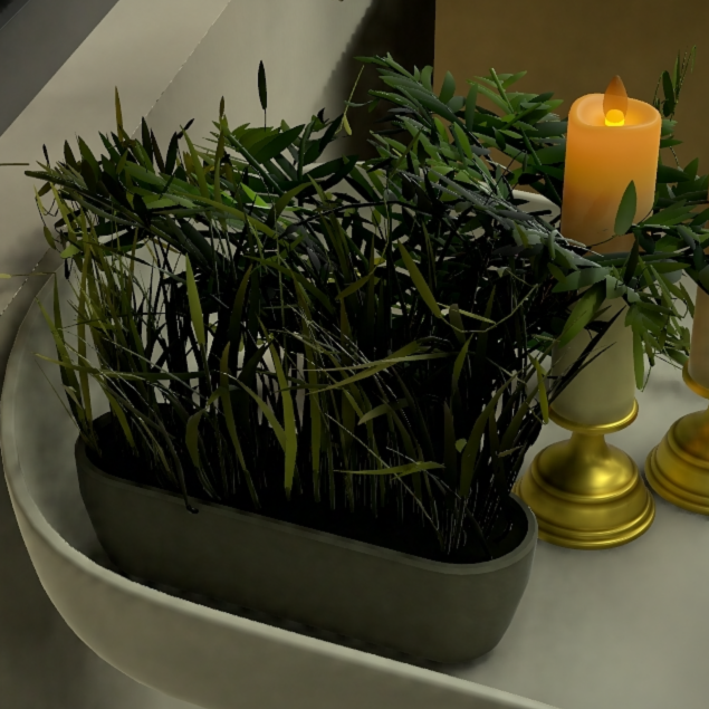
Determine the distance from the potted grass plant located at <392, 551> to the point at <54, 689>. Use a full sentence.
The estimated distance from the point at <54, 689> to the potted grass plant located at <392, 551> is 12.0 in.

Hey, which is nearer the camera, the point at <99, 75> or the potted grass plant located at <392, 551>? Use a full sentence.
In the comparison between the point at <99, 75> and the potted grass plant located at <392, 551>, the closer to the camera is the potted grass plant located at <392, 551>.

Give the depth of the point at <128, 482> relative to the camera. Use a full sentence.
The estimated depth of the point at <128, 482> from the camera is 33.0 in.

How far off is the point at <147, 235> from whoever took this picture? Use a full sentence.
Seen from the camera, the point at <147, 235> lies at a depth of 34.9 in.

